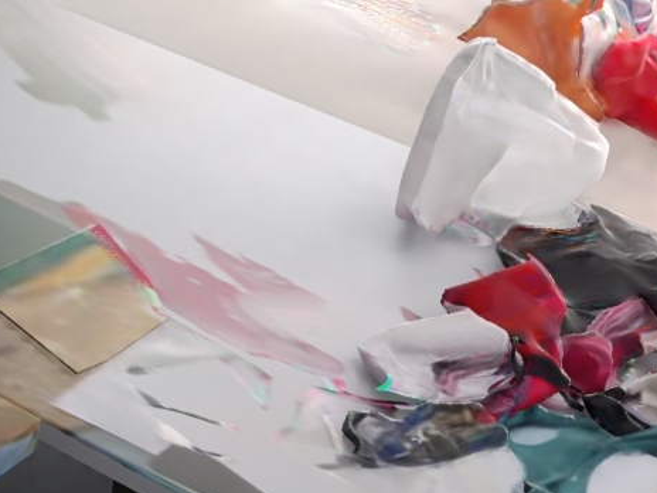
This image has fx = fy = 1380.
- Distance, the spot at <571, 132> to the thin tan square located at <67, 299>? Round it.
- Approx. 0.7 m
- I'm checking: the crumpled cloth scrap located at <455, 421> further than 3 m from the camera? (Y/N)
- N
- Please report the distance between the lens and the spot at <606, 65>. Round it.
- Approx. 2.4 m
